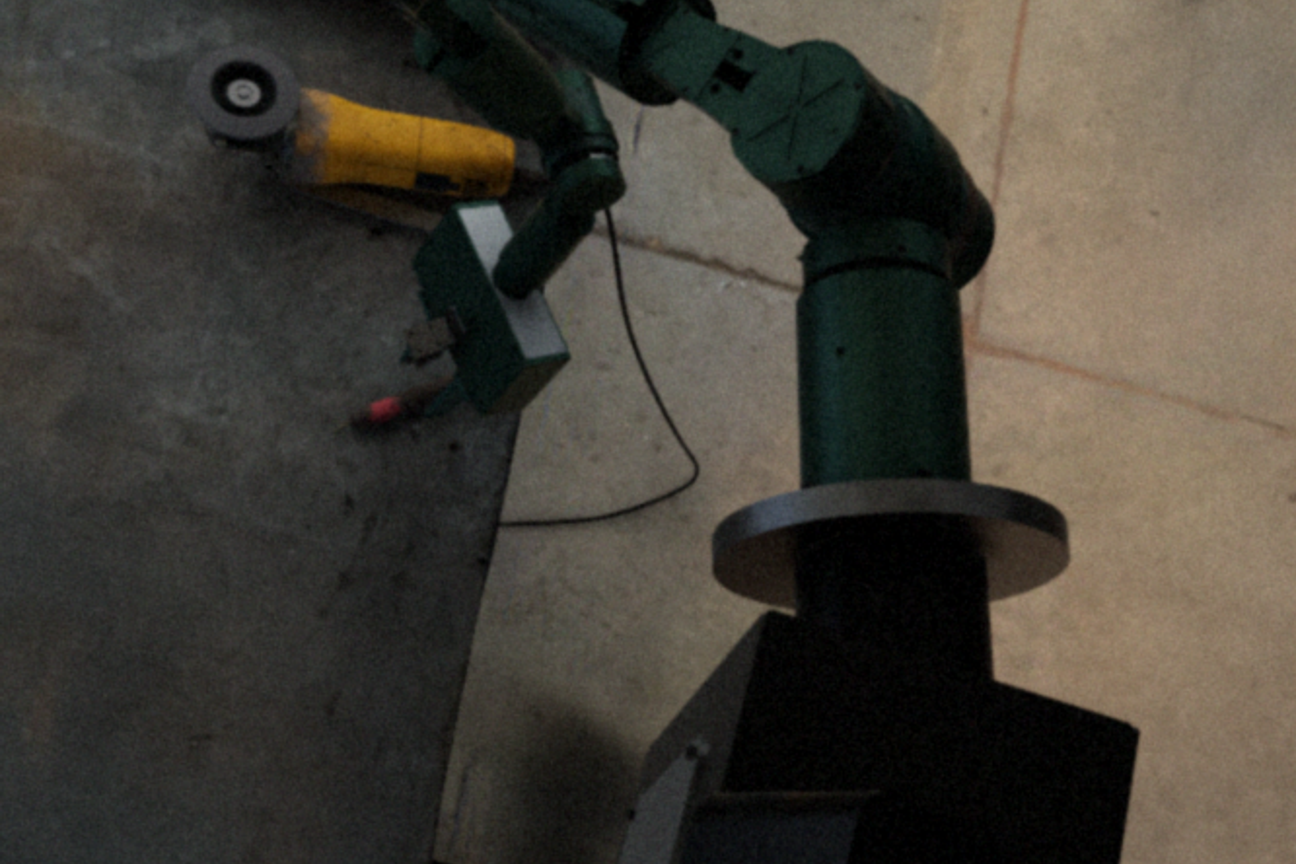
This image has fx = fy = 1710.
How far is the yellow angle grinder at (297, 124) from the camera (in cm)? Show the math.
Actual size ≈ 28.9 cm
Opposite edges: (186, 85), (500, 196)
Size in the image = √((500 − 186)² + (196 − 85)²) = 333 px
Depth = focal length × actual size ÷ size in the image = 1710 × 28.9 ÷ 333 = 148.4 cm
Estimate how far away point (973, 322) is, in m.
2.783
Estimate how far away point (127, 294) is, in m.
1.493
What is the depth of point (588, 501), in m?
2.518
